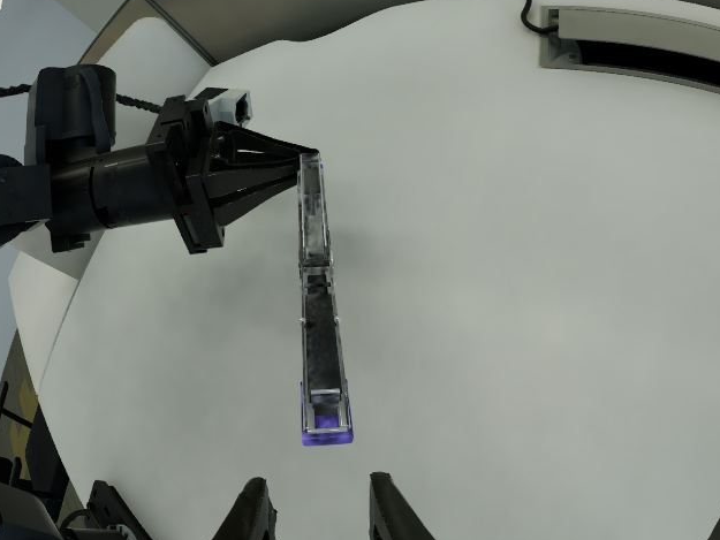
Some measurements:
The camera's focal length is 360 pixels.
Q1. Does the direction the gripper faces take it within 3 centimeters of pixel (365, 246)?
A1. No.

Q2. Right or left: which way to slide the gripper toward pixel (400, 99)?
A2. Right.

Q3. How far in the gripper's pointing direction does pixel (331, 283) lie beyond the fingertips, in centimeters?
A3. 9 centimeters.

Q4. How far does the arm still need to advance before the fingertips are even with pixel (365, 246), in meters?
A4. 0.20 meters.

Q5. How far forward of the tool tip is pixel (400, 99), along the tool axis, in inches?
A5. 12 inches.

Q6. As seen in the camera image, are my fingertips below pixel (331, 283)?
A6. Yes.

